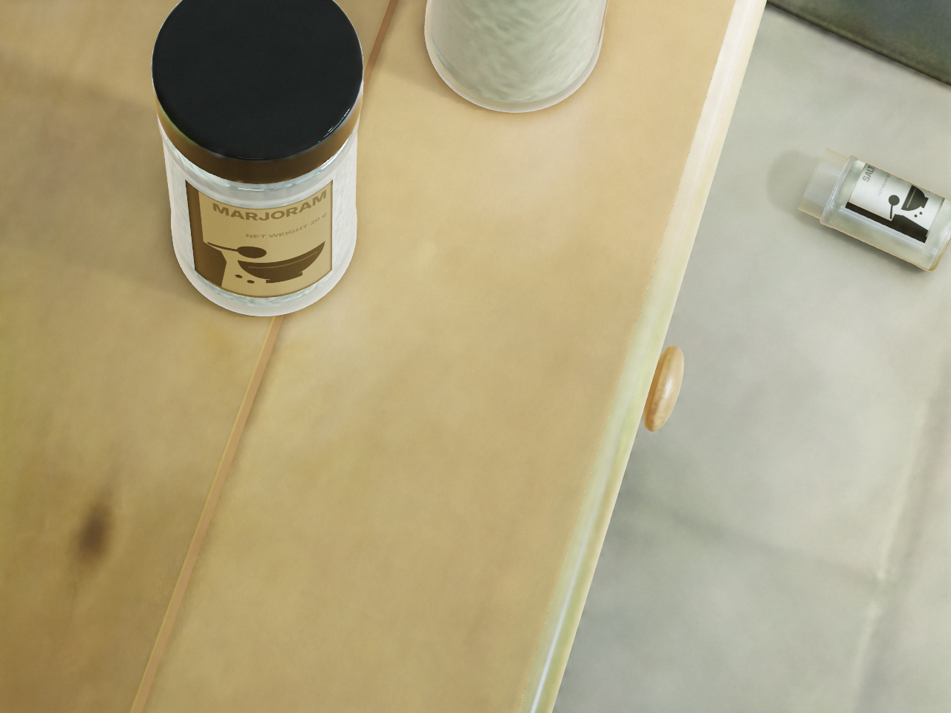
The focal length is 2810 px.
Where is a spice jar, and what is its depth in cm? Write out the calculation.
Pixel: (877, 223)
Endpoints: (865, 242), (896, 175)
Span in the image = sqrt((896 - 865)^2 + (242 - 175)^2) = 74 px
True span ≈ 4.3 cm
Depth = focal length * true span / span in the image = 2810 * 4.3 / 74 = 163.3 cm
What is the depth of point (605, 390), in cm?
66.2
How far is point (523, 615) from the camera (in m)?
0.641
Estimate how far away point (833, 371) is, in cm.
162.6
